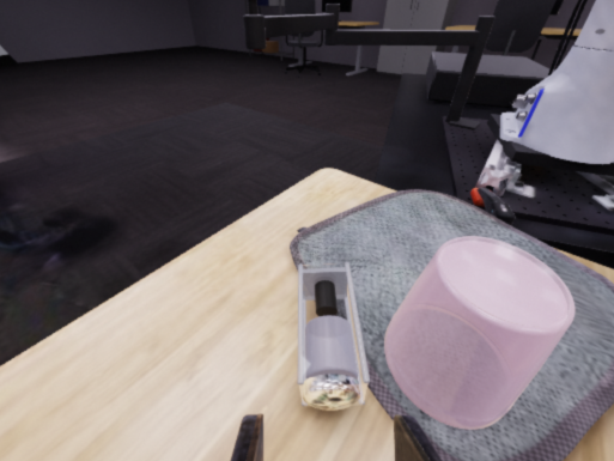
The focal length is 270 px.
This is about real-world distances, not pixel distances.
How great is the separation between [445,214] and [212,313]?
25.6 cm

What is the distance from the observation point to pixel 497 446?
0.498ft

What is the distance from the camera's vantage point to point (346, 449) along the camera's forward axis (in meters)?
0.153

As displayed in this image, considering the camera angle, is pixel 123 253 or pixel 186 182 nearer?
pixel 123 253

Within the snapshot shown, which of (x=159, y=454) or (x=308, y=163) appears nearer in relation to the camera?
(x=159, y=454)

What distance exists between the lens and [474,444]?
0.153 meters

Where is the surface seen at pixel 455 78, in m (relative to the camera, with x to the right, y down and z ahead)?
(0.461, -0.481, 0.830)

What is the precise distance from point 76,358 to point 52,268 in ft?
4.612

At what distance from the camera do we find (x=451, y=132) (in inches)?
25.96

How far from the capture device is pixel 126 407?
0.536 feet

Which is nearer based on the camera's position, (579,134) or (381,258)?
(381,258)

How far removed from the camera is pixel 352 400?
14.9 centimetres

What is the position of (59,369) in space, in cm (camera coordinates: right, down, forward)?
(-15.9, 8.7, 17.8)

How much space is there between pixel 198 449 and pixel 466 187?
49.1cm

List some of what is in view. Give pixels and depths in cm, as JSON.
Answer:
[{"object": "small gray dispenser", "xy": [324, 359], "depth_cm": 15.0}, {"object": "pink cup", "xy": [480, 325], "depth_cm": 11.7}]

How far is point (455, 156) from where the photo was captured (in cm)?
55.7

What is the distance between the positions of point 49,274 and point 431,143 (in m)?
1.551

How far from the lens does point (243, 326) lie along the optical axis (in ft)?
0.667
